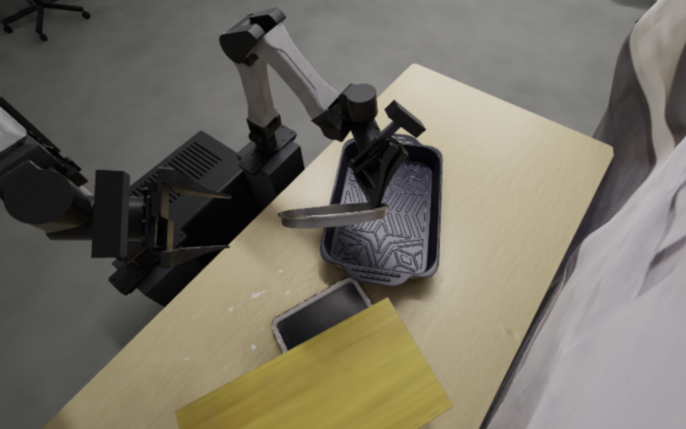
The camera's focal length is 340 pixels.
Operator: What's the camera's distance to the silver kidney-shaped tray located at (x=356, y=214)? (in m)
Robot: 0.535 m
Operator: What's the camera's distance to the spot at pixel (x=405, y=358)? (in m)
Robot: 0.590 m
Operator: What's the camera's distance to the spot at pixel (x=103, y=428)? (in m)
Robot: 0.691 m
